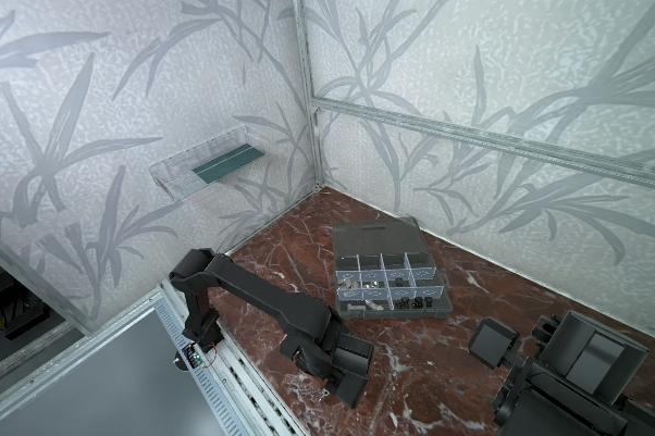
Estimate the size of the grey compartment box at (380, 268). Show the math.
True size ≈ 30.3 cm
Opposite edges: (334, 270), (437, 266)
Size in the image = √((437 − 334)² + (270 − 266)²) = 103 px
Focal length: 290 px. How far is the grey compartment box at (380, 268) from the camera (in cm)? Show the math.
Depth = focal length × true size / size in the image = 290 × 30.3 / 103 = 85.3 cm
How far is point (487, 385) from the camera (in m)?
0.65
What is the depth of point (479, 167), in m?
0.81
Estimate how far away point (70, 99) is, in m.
0.68
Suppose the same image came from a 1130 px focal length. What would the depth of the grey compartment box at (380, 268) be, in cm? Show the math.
Depth = focal length × true size / size in the image = 1130 × 30.3 / 103 = 332.4 cm
